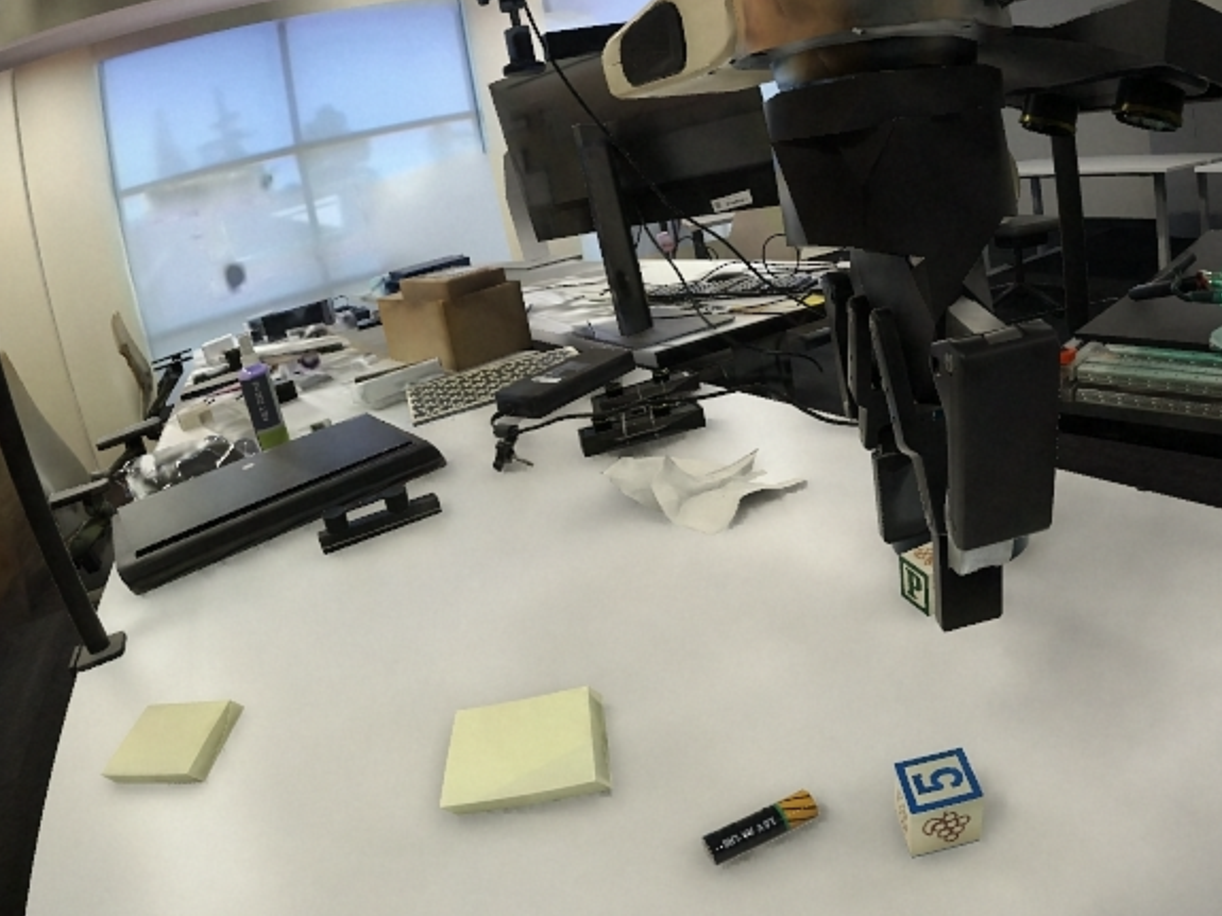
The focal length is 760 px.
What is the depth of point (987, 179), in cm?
19.0
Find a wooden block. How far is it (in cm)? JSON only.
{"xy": [944, 793], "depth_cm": 25.7}
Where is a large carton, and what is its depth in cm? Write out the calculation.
Position in the image: (468, 343)
Edge pixels: (452, 299), (459, 371)
Span in pixels = √((459 - 452)² + (371 - 299)²) = 72 px
Physical span ≈ 13.1 cm
Distance from the camera = focal length × physical span / span in pixels = 760 × 13.1 / 72 = 138.3 cm
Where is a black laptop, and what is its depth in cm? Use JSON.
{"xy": [345, 475], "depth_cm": 76.6}
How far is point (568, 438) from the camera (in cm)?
85.4
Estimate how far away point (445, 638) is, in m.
0.483
